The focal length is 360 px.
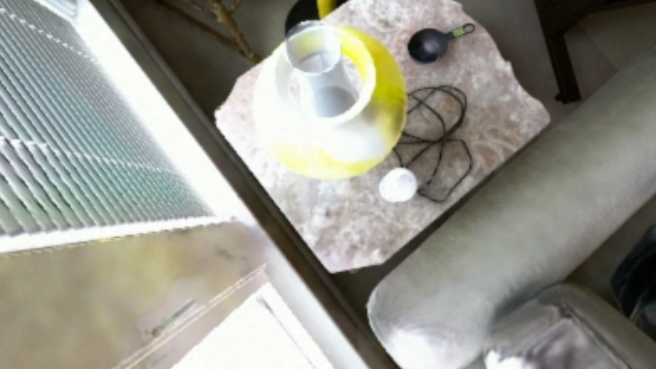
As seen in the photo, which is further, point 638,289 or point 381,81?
point 638,289

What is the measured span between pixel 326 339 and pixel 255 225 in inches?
11.87

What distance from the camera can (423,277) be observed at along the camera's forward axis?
67.9 centimetres

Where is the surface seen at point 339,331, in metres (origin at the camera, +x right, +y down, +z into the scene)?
(0.040, 0.329, 0.855)

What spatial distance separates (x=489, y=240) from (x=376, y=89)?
403 mm

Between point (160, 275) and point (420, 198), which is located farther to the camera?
point (420, 198)

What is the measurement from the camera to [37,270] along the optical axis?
0.333 m

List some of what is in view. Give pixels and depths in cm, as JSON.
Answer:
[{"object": "yellow glass shade", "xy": [338, 148], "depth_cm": 43.0}, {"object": "black measuring cup", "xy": [435, 49], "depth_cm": 81.9}, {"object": "water bottle", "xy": [396, 195], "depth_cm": 65.3}]

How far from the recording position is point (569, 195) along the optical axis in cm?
62.9

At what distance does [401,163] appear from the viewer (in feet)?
2.651

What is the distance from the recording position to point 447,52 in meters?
0.818

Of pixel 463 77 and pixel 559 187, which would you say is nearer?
pixel 559 187

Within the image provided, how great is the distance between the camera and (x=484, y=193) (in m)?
0.730

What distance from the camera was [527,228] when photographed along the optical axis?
2.081ft

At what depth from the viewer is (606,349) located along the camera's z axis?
434mm

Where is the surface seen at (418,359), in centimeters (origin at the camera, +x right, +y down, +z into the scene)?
(16.8, 30.7, 64.7)

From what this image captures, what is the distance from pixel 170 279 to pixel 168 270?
14 millimetres

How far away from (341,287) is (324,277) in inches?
4.27
